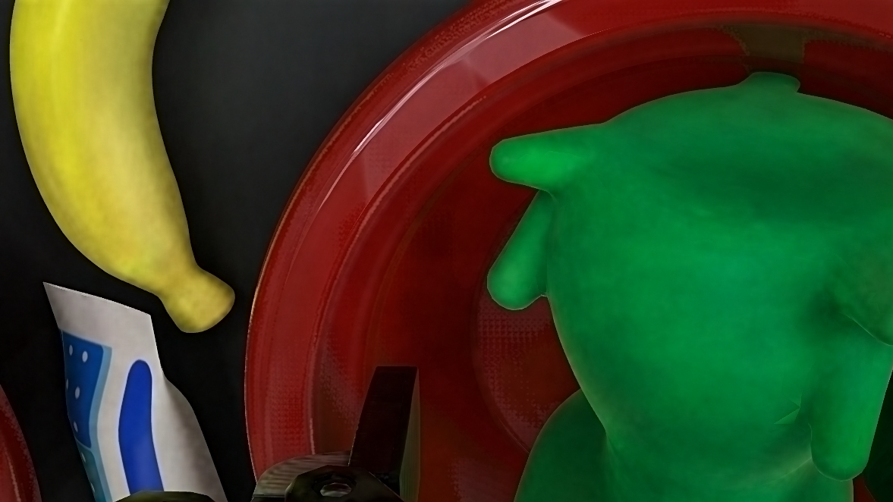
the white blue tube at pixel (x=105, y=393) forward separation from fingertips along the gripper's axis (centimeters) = 3.6
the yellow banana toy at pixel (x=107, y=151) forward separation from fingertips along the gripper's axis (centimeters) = 3.5
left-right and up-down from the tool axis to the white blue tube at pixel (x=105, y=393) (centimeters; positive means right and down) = -10.8, 1.6
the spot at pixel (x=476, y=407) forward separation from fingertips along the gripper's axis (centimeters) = 5.5
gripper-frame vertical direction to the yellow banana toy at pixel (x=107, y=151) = up
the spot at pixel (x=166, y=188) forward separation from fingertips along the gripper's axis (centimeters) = 4.4
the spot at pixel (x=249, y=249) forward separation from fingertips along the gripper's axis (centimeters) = 6.2
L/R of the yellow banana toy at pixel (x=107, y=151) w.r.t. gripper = left
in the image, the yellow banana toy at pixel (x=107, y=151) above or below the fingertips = above
